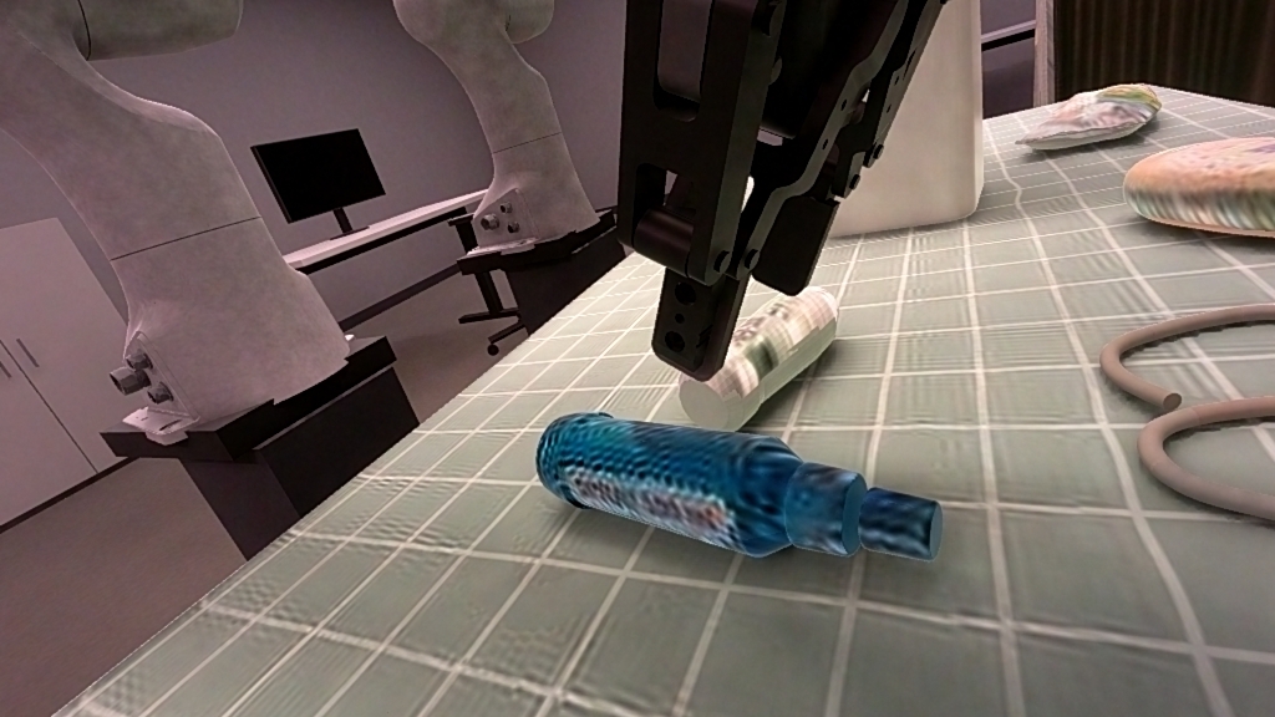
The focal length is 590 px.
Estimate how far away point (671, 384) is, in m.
0.350
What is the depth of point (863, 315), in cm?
36.4
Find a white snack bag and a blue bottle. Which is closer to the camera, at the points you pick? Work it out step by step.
White snack bag: pixel (1129, 110), depth ≈ 55.5 cm
Blue bottle: pixel (633, 463), depth ≈ 21.7 cm
Comparison: 21.7 < 55.5
Closer: blue bottle
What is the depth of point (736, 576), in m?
0.198
